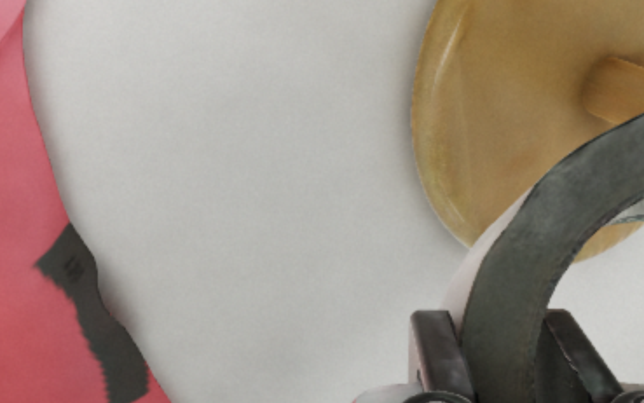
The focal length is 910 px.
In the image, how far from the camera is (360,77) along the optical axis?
0.305m

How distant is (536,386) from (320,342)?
183 mm

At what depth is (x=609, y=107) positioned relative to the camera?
33.0 cm

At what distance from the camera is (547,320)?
162mm

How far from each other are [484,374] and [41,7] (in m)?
0.161

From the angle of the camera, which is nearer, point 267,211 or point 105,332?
point 105,332

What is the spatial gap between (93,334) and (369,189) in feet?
0.350

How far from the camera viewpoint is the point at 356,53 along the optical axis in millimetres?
301

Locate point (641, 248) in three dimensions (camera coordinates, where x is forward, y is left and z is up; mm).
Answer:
(419, -149, -22)

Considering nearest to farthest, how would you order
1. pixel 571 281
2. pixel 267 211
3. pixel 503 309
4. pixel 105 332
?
pixel 503 309
pixel 105 332
pixel 267 211
pixel 571 281

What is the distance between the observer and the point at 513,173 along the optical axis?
1.112 feet

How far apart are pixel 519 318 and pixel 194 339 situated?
0.588ft

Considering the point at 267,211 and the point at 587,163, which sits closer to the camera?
the point at 587,163

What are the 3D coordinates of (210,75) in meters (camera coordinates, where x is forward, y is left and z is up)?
(0.278, 0.034, 0.038)

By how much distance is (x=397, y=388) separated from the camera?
5.65 inches

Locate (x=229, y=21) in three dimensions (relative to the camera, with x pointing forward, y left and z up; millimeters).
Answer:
(274, 28, 54)

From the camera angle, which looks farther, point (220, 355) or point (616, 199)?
point (220, 355)

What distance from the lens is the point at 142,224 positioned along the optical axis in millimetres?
286

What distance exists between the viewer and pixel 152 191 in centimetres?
28.4

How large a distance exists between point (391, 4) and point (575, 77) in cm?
8.2

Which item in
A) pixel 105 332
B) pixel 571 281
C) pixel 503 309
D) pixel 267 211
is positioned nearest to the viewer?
pixel 503 309

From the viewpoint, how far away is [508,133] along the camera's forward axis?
330mm

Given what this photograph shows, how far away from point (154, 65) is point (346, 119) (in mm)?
71
